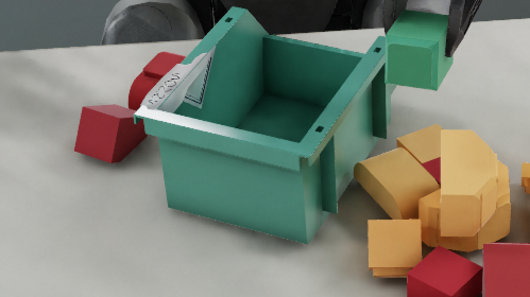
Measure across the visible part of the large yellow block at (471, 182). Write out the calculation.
Actual span ≈ 3.4 cm
Edges: (440, 182), (497, 182)
Span in the image = 497 - 440 = 57 px
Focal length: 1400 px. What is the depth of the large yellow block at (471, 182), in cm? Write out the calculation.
Depth = focal length * actual span / span in the image = 1400 * 3.4 / 57 = 83.5 cm
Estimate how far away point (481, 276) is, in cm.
80.9
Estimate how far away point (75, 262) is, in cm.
86.6
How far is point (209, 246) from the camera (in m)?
0.87
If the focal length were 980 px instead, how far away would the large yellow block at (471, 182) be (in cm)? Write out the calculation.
Depth = focal length * actual span / span in the image = 980 * 3.4 / 57 = 58.5 cm
